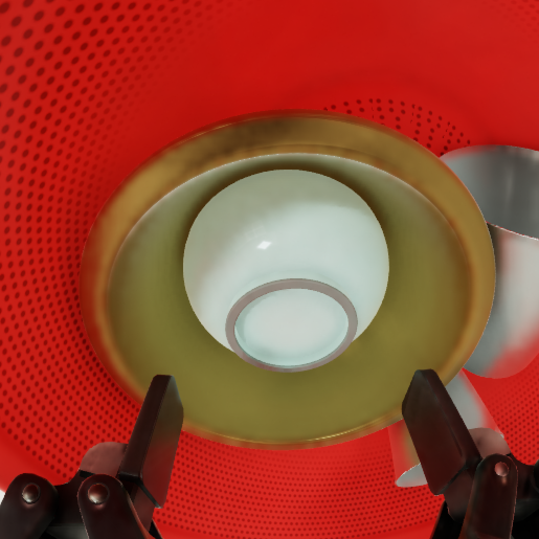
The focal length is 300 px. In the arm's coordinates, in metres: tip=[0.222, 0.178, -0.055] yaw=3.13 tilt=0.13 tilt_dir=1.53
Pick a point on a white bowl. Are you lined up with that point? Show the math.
White bowl: at (316, 287)
Where the gripper would land: (289, 298)
Error right in the image ~ 0.011 m
Error up in the image ~ 0.012 m
Image right, in the arm's axes = (cos(yaw), sin(yaw)) = (cos(3.13), sin(3.13)) = (-1.000, 0.012)
Image up, in the arm's axes = (-sin(yaw), cos(yaw)) = (-0.012, -1.000)
Move = error right * image right + error up * image up = 0.011 * (-1.000, 0.012) + 0.012 * (-0.012, -1.000) = (-0.011, -0.012) m
Goal = tip + move = (0.222, 0.178) + (-0.011, -0.012) = (0.211, 0.166) m
Length of the move = sqrt((-0.011)**2 + (-0.012)**2) = 0.016 m
Lined up (within 0.02 m)? 0.016 < 0.02, so yes
